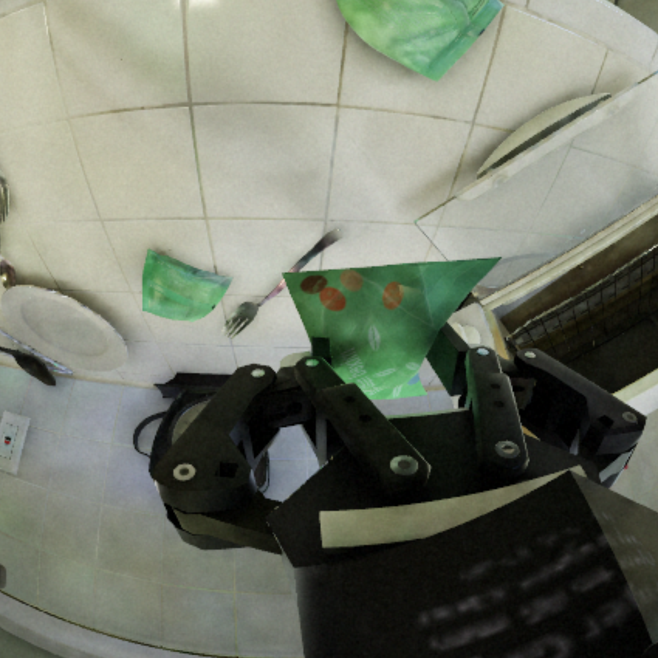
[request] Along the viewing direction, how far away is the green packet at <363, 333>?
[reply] 145 mm
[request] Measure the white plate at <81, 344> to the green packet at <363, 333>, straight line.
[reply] 507 mm
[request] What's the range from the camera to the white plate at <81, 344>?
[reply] 462 mm
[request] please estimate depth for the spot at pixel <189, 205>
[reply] 288 mm
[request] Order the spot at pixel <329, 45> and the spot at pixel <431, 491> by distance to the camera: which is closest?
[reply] The spot at pixel <431, 491>
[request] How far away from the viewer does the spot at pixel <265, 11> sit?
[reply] 160 mm
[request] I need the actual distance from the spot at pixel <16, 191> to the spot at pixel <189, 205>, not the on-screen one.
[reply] 199 mm
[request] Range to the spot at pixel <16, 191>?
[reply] 243 mm
